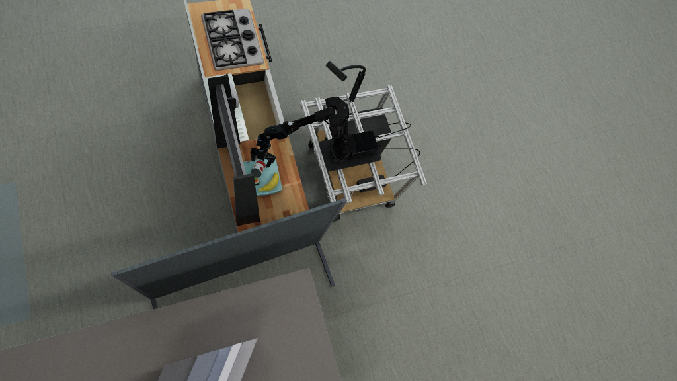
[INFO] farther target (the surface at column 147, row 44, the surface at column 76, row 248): The surface at column 147, row 44
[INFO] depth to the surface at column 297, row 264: 238 cm
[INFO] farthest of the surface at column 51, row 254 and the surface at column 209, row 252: The surface at column 51, row 254
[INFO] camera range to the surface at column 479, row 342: 242 cm
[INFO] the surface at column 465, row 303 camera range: 247 cm
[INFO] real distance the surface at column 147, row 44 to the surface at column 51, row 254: 120 cm
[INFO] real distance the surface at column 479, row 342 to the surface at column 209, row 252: 146 cm
